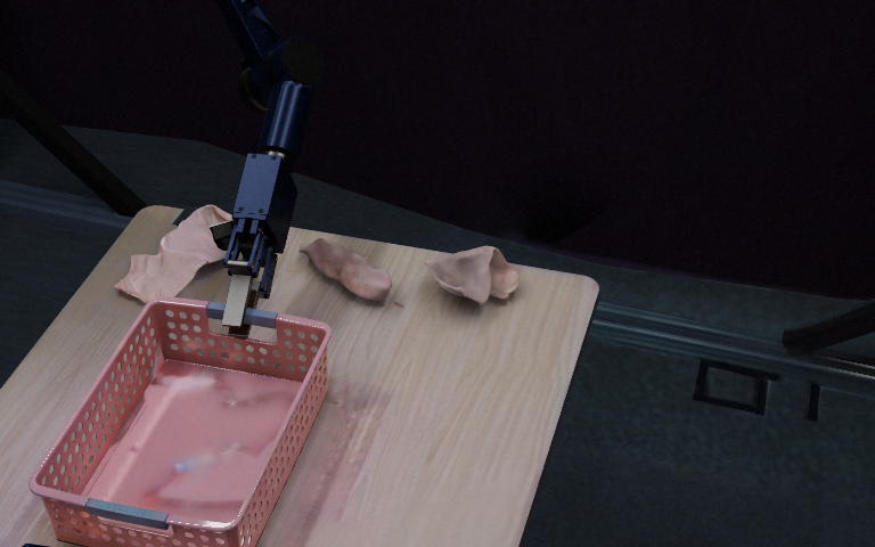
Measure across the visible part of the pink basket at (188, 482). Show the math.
True span ≈ 22.0 cm
Edge pixels: (92, 385), (289, 477)
Apparent span = √((289 − 92)² + (477 − 385)²) = 217 px
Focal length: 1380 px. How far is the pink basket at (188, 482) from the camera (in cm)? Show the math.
Depth = focal length × true span ÷ apparent span = 1380 × 22.0 ÷ 217 = 139.9 cm
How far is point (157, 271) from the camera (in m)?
1.655
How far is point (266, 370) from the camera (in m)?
1.502
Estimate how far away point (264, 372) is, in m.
1.504
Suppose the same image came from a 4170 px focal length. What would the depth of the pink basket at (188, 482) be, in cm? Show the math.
Depth = focal length × true span ÷ apparent span = 4170 × 22.0 ÷ 217 = 422.8 cm
